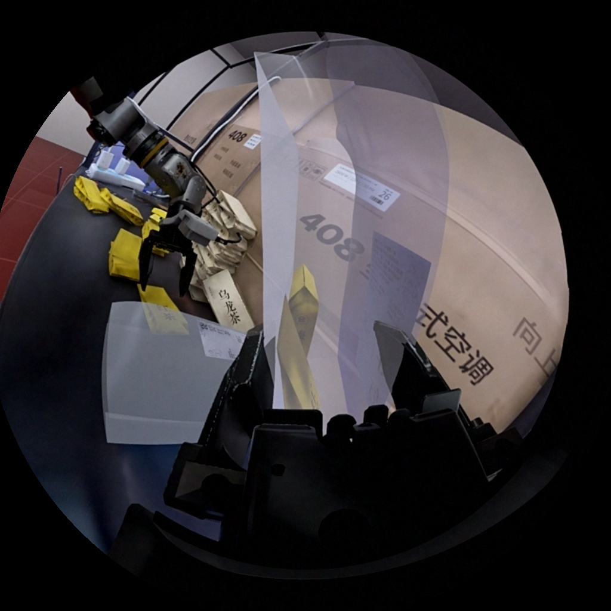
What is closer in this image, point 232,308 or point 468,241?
point 468,241

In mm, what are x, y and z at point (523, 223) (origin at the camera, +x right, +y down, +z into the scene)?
(336, -127, 202)

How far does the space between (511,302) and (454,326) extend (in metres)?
0.096

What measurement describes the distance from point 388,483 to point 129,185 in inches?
35.00

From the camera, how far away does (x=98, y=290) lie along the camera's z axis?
218 millimetres

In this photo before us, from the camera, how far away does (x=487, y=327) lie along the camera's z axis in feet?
0.722

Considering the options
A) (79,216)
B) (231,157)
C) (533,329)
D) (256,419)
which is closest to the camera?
(256,419)

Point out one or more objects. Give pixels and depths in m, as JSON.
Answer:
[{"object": "white sachet", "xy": [227, 199], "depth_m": 0.393}, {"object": "yellow sachet", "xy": [92, 193], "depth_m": 0.284}, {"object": "single beige sachet", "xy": [230, 310], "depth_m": 0.381}]

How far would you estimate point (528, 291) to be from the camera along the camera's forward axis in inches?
7.65

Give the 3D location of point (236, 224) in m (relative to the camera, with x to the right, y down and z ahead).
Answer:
(-0.125, -0.146, 0.366)

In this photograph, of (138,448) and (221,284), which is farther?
(221,284)

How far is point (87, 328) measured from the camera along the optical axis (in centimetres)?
17.1

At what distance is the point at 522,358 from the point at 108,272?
2.078 feet

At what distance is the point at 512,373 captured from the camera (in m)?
0.193

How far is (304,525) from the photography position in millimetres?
16

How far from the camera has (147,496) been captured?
0.333 feet

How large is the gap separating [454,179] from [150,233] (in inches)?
19.01

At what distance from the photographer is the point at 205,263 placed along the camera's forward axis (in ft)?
1.294
